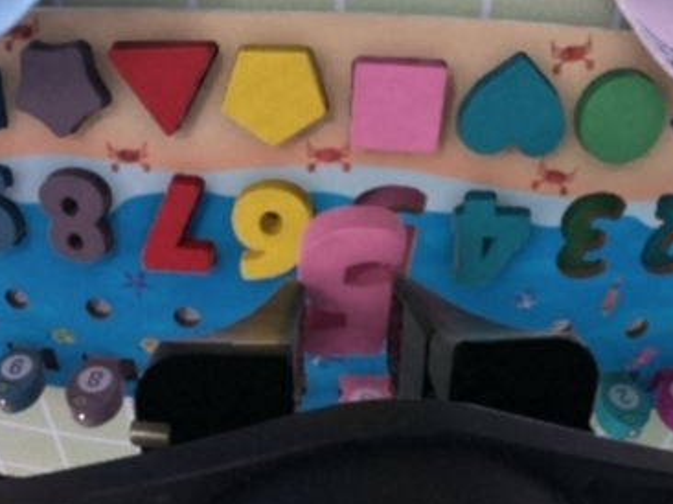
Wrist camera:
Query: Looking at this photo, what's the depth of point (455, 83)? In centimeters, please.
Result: 19.6 centimeters
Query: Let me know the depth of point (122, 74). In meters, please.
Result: 0.187 meters
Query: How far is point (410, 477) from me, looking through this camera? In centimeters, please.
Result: 6.4 centimeters
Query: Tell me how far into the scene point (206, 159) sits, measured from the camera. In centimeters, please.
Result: 21.1 centimeters
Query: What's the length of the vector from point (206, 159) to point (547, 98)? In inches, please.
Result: 4.5 inches
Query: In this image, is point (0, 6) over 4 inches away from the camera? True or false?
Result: true
